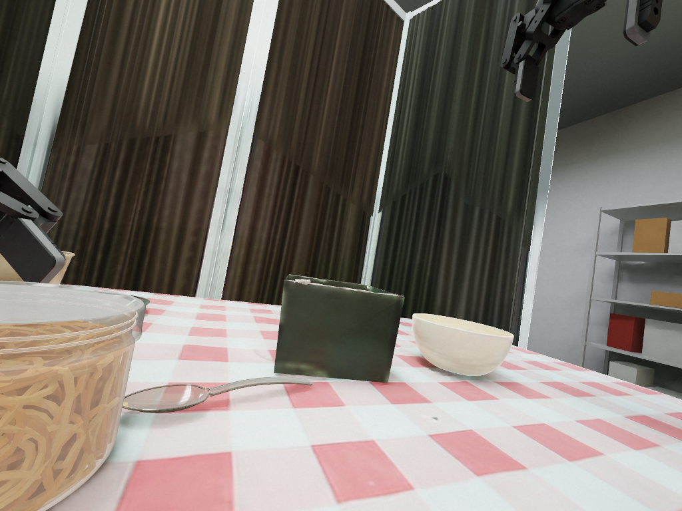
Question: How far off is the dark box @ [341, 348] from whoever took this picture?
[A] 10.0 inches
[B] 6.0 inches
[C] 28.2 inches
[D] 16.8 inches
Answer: A

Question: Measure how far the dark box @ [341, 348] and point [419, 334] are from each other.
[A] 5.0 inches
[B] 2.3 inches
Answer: A

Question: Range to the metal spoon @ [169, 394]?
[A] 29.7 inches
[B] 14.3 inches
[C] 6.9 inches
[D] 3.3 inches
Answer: C

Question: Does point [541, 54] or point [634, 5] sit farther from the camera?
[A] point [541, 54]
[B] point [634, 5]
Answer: A

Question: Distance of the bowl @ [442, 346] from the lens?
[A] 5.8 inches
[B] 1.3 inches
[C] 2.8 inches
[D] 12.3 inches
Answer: D

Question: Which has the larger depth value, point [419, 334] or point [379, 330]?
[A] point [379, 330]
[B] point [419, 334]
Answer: B

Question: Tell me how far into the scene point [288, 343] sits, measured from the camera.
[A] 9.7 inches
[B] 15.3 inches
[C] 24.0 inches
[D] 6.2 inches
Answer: A

